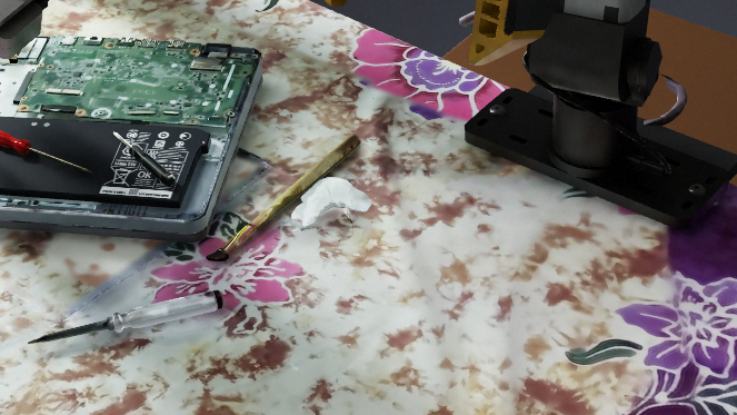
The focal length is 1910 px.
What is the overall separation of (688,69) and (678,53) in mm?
31

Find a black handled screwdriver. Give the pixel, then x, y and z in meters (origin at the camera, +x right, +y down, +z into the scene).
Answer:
[158,167], at (-0.154, -0.029, 1.403)

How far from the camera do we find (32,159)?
1.432 meters

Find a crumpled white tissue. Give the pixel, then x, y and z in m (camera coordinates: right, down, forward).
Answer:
[329, 188], at (-0.029, -0.014, 1.422)

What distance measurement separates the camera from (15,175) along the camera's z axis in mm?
1419

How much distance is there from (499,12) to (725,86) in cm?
104.6

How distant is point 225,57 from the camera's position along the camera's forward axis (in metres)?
1.522

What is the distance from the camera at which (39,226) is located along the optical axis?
140.5 centimetres

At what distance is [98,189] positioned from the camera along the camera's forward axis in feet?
4.596

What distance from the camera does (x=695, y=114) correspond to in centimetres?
197.7

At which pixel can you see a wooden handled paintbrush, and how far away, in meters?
[288, 195], 1.418 meters

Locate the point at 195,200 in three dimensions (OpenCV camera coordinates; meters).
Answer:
(-0.127, -0.005, 1.400)

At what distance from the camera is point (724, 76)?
6.650ft

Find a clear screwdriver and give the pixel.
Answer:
(179, 305)

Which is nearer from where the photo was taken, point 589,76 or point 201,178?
point 589,76

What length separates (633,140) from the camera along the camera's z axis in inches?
55.56

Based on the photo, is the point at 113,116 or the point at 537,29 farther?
the point at 113,116

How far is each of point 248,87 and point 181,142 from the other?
0.284 feet

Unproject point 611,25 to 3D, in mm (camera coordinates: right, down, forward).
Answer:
(167, -125, 1308)

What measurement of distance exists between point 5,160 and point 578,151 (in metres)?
0.428

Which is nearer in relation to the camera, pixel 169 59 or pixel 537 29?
pixel 537 29
